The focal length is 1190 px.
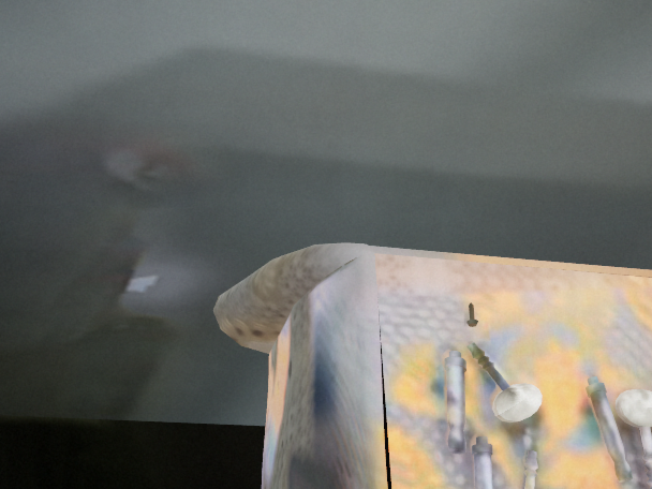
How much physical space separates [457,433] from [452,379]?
21mm

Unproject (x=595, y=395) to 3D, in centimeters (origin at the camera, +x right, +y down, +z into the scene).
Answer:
(10.5, 5.8, 45.9)

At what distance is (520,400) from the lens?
1.459ft

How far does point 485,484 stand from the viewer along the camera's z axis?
1.407 feet

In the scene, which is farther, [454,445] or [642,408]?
[642,408]

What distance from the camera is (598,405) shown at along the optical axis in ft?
1.50

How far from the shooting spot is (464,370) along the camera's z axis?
448 mm

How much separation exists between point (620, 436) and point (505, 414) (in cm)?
5.0

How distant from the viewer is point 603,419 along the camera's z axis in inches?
17.96

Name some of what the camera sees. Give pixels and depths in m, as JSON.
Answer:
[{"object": "slim silver cylinder", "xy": [459, 444], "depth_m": 0.432}, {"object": "white button tuning peg", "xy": [517, 395], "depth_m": 0.446}]

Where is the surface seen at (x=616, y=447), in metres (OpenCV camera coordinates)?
(0.111, 0.078, 0.452)

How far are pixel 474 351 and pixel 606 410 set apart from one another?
0.06 meters

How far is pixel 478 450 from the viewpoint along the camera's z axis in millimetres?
434

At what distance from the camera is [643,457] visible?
0.46m

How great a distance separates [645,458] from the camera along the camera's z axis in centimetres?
45.7
